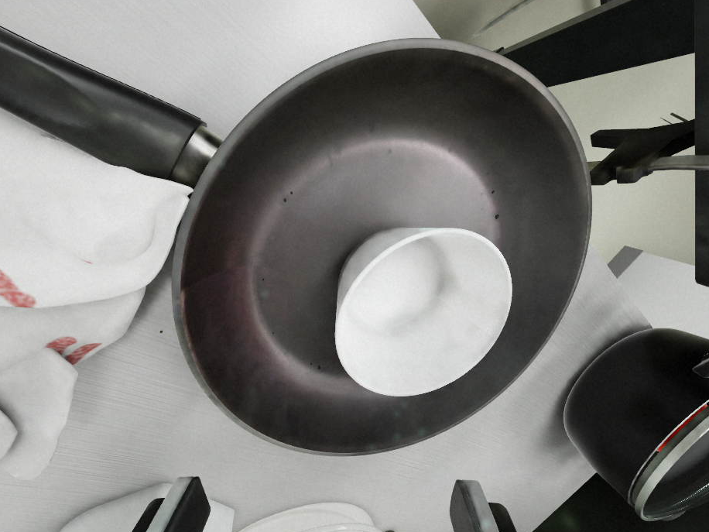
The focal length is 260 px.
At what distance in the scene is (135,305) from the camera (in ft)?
0.503

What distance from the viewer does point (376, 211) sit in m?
0.213

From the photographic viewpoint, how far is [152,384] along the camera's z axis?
0.225 metres

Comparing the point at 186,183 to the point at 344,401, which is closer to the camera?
the point at 186,183

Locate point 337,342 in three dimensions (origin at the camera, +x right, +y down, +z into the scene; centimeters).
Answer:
(-1.1, 4.8, 16.7)

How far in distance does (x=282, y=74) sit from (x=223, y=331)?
6.98 inches

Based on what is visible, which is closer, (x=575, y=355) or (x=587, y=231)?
(x=587, y=231)

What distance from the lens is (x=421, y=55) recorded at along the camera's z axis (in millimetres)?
137

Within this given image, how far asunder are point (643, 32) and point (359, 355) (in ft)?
1.521

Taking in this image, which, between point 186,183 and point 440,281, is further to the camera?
point 440,281

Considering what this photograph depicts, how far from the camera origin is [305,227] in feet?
0.667

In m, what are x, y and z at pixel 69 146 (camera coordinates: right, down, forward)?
(-0.125, -0.052, 0.116)

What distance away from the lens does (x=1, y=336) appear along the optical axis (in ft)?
0.462

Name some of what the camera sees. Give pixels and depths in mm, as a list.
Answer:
- small white bowl (394,290): 238 mm

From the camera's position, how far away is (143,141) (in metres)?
0.118

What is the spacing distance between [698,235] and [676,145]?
4.14 inches

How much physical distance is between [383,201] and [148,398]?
259mm

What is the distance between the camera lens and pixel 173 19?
145 mm
